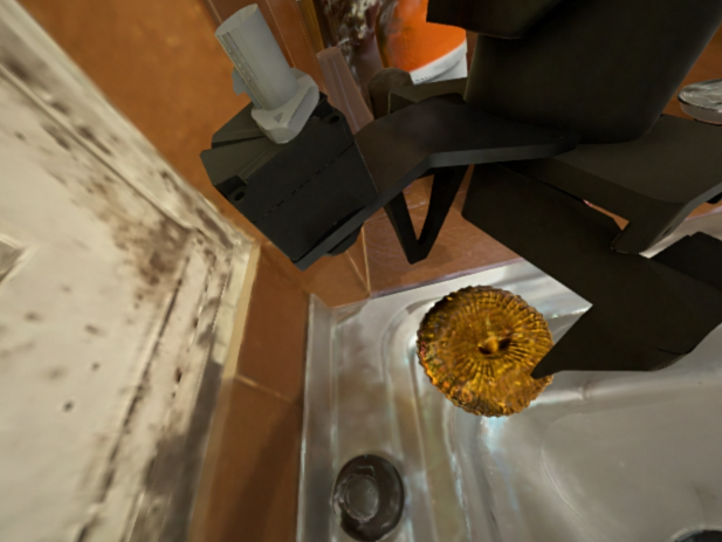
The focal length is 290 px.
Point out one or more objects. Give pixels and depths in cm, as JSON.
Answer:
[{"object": "black knob", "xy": [364, 506], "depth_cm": 15.2}, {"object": "gold ribbed disc", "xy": [481, 338], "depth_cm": 19.2}]

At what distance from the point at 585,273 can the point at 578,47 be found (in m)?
0.052

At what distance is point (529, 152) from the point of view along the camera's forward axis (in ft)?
0.231

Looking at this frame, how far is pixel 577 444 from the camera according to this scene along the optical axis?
0.266 meters

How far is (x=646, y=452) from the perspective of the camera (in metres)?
0.247

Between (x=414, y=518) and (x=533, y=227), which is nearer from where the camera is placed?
(x=533, y=227)

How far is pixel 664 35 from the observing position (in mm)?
64

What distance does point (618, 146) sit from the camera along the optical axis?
77 mm

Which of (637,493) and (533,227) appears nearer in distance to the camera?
(533,227)

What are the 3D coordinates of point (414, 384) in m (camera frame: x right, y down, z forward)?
(0.042, 0.090, 0.214)

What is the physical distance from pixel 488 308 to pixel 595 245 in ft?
0.427

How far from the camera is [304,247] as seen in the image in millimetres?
63

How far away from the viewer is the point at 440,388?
175 mm

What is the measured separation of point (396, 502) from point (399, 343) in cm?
11.0

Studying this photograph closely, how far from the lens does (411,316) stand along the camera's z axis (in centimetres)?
24.4

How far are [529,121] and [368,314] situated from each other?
19.6cm

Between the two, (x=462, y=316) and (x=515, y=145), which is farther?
(x=462, y=316)

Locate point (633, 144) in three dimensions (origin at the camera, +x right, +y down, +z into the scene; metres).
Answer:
(0.074, -0.033, 0.078)
